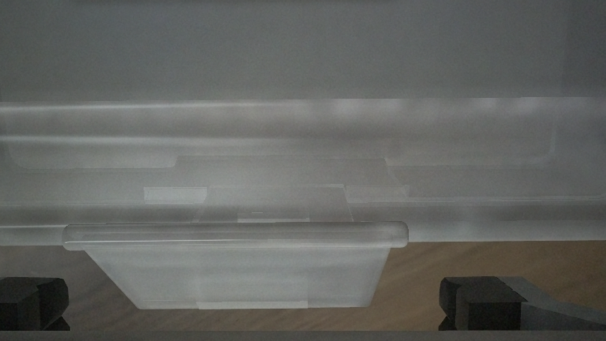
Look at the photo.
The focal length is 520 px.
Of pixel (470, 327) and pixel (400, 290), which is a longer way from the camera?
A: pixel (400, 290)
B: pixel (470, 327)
A
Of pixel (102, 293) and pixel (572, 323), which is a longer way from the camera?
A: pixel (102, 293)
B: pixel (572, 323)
A
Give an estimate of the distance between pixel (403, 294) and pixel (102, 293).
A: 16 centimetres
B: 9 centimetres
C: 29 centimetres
A
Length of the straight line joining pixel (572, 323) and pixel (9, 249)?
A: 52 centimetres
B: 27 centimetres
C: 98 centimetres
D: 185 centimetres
B
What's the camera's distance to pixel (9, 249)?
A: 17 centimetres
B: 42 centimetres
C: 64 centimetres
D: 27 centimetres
D
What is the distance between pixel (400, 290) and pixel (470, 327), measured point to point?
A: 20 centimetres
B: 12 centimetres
A
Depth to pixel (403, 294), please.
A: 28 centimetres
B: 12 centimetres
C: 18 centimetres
A
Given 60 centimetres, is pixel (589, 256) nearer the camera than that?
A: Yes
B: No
A
